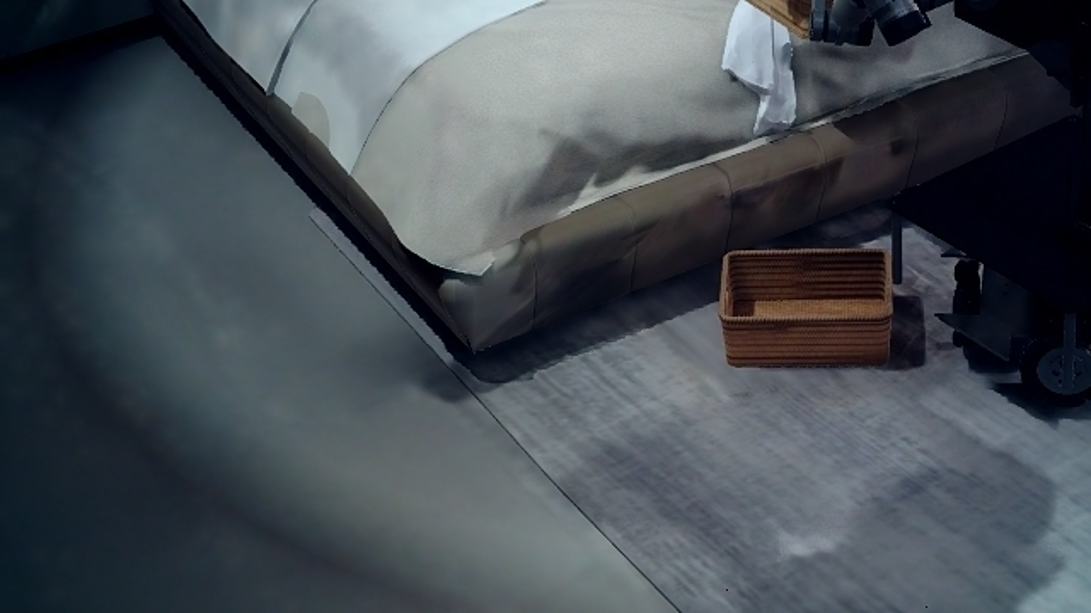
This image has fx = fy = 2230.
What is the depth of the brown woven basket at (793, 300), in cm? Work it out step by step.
Physical size ≈ 34.4 cm
Opposite edges: (719, 309), (893, 306)
Size in pixels = √((893 - 719)² + (309 - 306)²) = 174 px
Distance from the camera = focal length × physical size / size in pixels = 2230 × 34.4 / 174 = 440.9 cm
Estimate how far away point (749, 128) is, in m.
4.655
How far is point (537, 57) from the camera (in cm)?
459.5
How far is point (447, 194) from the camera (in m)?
4.413
